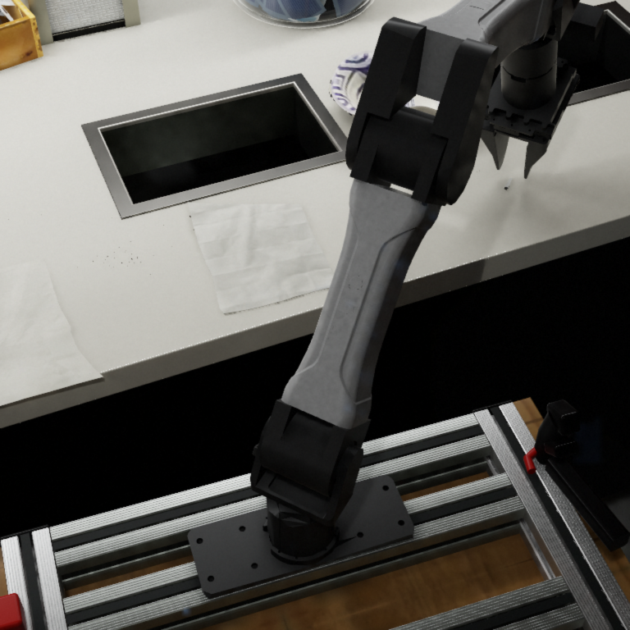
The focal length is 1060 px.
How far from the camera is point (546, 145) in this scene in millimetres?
1124

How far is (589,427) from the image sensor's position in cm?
161.3

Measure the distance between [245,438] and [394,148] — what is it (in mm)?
557

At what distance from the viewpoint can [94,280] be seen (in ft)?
3.631

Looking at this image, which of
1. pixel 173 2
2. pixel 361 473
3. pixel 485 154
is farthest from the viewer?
pixel 173 2

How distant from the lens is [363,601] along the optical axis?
0.975 m

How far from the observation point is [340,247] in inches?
44.99

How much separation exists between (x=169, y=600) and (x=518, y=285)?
0.593 metres

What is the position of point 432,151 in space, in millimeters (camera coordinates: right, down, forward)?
(91, -126, 815)

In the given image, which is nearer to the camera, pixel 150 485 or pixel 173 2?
pixel 150 485

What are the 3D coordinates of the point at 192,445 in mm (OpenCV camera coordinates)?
(-145, 155, 1253)

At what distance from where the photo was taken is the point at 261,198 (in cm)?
119.8

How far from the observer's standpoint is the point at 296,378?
87.2cm

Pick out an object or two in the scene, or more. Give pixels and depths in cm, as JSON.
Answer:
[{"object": "white thin paper towel", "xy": [244, 235], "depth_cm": 114.6}]

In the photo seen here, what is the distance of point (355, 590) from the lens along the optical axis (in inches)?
38.71

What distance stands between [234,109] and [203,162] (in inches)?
4.69

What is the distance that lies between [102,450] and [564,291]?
1.969ft

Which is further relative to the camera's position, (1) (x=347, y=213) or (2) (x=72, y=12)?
(2) (x=72, y=12)
